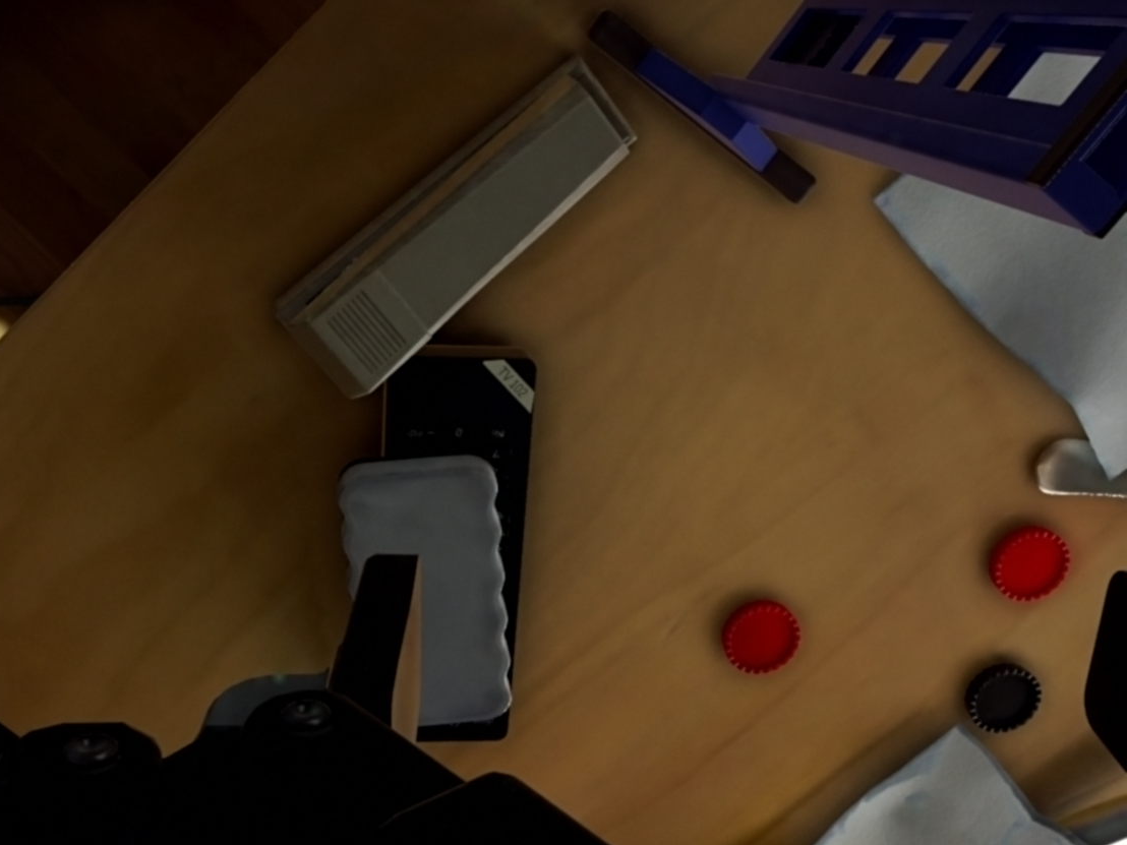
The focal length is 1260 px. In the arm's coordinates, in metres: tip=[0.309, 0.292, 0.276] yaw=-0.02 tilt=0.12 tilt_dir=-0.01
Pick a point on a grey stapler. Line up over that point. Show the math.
Grey stapler: at (433, 231)
Going straight down, the gripper lands at: (513, 238)
Error right in the picture ≈ -0.027 m
Error up in the picture ≈ 0.003 m
Picture right, in the arm's axes = (cos(yaw), sin(yaw)) = (cos(-0.02), sin(-0.02)) = (1.000, -0.020)
Picture up, in the arm's axes = (-sin(yaw), cos(yaw)) = (0.020, 1.000)
Move = error right × picture right + error up × picture up = -0.027 × (1.000, -0.020) + 0.003 × (0.020, 1.000) = (-0.027, 0.004) m
Target = tip + move = (0.309, 0.292) + (-0.027, 0.004) = (0.282, 0.296) m
Length of the move = √((-0.027)² + 0.004²) = 0.027 m
Lined up already (within 0.02 m)? 0.027 ≥ 0.02, so no
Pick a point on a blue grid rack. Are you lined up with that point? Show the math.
Blue grid rack: at (1085, 133)
Going straight down, the gripper lands at: (513, 238)
Error right in the picture ≈ 0.074 m
Error up in the picture ≈ 0.053 m
Picture right, in the arm's axes = (cos(yaw), sin(yaw)) = (cos(-0.02), sin(-0.02)) = (1.000, -0.020)
Picture up, in the arm's axes = (-sin(yaw), cos(yaw)) = (0.020, 1.000)
Move = error right × picture right + error up × picture up = 0.074 × (1.000, -0.020) + 0.053 × (0.020, 1.000) = (0.075, 0.052) m
Target = tip + move = (0.309, 0.292) + (0.075, 0.052) = (0.384, 0.344) m
Length of the move = √(0.075² + 0.052²) = 0.091 m
Lined up (within 0.02 m)? 0.091 ≥ 0.02, so no
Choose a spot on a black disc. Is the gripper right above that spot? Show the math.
Black disc: at (987, 705)
Going straight down, the gripper lands at: (513, 238)
Error right in the picture ≈ 0.217 m
Error up in the picture ≈ -0.212 m
Picture right, in the arm's axes = (cos(yaw), sin(yaw)) = (cos(-0.02), sin(-0.02)) = (1.000, -0.020)
Picture up, in the arm's axes = (-sin(yaw), cos(yaw)) = (0.020, 1.000)
Move = error right × picture right + error up × picture up = 0.217 × (1.000, -0.020) + (-0.212) × (0.020, 1.000) = (0.213, -0.216) m
Target = tip + move = (0.309, 0.292) + (0.213, -0.216) = (0.522, 0.076) m
Length of the move = √(0.213² + (-0.216)²) = 0.303 m
Lined up (within 0.02 m)? 0.303 ≥ 0.02, so no
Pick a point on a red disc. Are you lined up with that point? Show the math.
Red disc: at (1047, 555)
Going straight down, the gripper lands at: (513, 238)
Error right in the picture ≈ 0.232 m
Error up in the picture ≈ -0.140 m
Picture right, in the arm's axes = (cos(yaw), sin(yaw)) = (cos(-0.02), sin(-0.02)) = (1.000, -0.020)
Picture up, in the arm's axes = (-sin(yaw), cos(yaw)) = (0.020, 1.000)
Move = error right × picture right + error up × picture up = 0.232 × (1.000, -0.020) + (-0.140) × (0.020, 1.000) = (0.229, -0.145) m
Target = tip + move = (0.309, 0.292) + (0.229, -0.145) = (0.538, 0.147) m
Length of the move = √(0.229² + (-0.145)²) = 0.271 m
Lined up (within 0.02 m)? 0.271 ≥ 0.02, so no
